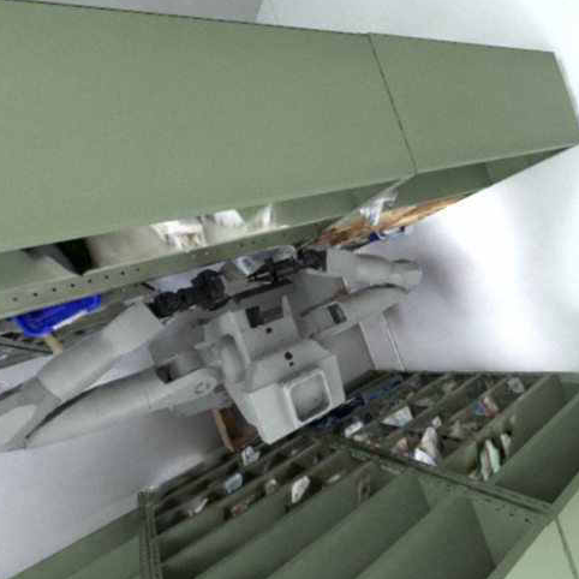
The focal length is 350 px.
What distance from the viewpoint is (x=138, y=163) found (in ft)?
2.05

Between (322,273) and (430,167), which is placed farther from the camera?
(322,273)

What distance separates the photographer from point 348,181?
2.574 ft

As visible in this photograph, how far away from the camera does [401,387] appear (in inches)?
92.30

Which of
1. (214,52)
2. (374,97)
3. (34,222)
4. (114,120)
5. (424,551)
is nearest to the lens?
(34,222)

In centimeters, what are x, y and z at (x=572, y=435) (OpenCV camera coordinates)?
(112.9, 58.0, 125.9)

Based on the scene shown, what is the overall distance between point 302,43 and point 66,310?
1.03 meters

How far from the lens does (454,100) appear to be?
98.8 cm

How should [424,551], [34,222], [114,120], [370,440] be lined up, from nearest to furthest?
[34,222] < [114,120] < [424,551] < [370,440]

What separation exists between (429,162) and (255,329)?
2.160 ft

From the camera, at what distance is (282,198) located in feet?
2.41

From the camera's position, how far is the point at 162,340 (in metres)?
2.31

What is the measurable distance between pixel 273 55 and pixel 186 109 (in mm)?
244

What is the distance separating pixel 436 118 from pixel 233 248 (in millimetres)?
715

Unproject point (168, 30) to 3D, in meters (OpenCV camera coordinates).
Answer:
(-0.210, -0.466, 0.691)

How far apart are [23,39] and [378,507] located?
151.1 cm

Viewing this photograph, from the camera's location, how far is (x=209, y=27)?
0.72 m

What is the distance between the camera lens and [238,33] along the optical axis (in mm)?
747

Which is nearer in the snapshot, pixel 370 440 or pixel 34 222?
pixel 34 222

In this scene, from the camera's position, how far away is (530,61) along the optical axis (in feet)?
3.95

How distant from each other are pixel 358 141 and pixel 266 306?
0.48 metres

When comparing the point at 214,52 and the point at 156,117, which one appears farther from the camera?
the point at 214,52

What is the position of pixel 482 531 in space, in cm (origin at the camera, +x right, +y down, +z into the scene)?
(64.7, 80.7, 108.2)
